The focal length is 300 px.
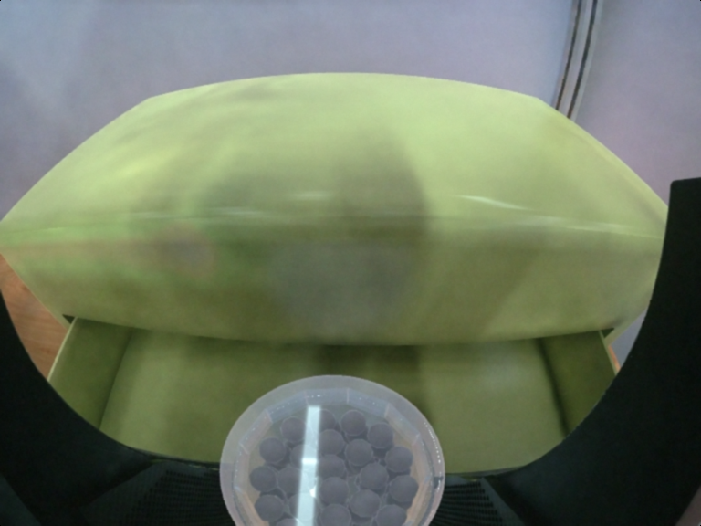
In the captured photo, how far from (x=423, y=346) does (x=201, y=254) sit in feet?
0.387

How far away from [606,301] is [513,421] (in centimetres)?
7.3

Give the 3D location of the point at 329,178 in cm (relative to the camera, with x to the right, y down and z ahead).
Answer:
(-0.5, -1.9, 6.4)

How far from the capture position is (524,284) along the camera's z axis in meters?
0.070

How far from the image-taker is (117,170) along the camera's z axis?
75 millimetres

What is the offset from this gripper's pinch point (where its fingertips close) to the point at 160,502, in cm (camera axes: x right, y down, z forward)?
(-3.2, -2.6, -5.0)

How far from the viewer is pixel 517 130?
9.7 cm

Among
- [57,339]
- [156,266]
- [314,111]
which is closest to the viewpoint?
[156,266]

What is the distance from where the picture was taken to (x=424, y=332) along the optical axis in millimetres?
86

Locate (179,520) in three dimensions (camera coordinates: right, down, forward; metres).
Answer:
(-0.037, 0.056, 0.041)

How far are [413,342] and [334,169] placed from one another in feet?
0.186

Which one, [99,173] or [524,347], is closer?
[99,173]

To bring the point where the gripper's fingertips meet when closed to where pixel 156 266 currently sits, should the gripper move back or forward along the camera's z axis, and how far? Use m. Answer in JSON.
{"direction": "back", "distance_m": 0.021}

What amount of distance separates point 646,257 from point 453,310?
68 mm

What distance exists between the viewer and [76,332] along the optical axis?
98 millimetres

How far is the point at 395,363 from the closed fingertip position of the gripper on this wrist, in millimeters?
64

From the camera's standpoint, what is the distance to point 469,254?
0.062 meters

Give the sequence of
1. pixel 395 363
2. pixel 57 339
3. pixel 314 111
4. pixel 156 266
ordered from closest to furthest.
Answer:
pixel 156 266
pixel 314 111
pixel 395 363
pixel 57 339

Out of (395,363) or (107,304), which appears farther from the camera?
(395,363)

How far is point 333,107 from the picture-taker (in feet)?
0.336

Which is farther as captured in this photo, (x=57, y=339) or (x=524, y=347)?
(x=57, y=339)

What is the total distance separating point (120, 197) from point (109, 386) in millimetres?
122

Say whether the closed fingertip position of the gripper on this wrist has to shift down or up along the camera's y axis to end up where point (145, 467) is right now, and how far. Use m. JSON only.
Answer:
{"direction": "up", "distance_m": 0.035}

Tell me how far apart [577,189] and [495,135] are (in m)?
0.035

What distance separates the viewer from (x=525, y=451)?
104 millimetres

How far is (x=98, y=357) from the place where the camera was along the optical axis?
0.367ft

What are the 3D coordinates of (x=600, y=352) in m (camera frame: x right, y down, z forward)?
(0.109, 0.039, 0.096)
